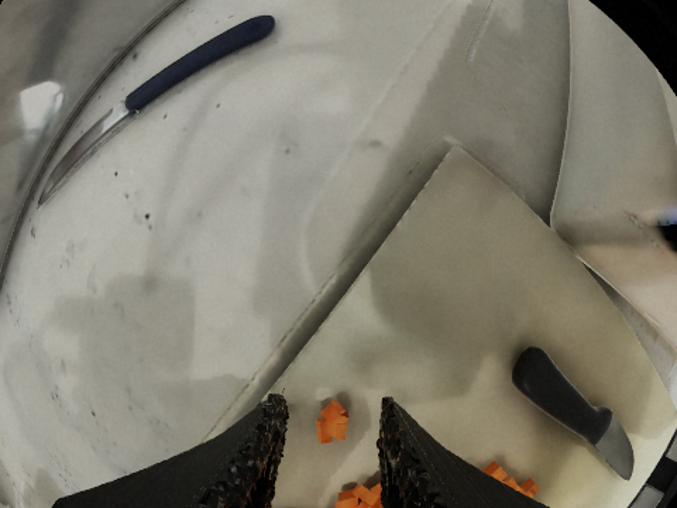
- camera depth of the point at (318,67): 12.5 centimeters
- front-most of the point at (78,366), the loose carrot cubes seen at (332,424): The loose carrot cubes seen at (332,424)
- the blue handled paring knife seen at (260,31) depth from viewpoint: 12.0 centimeters
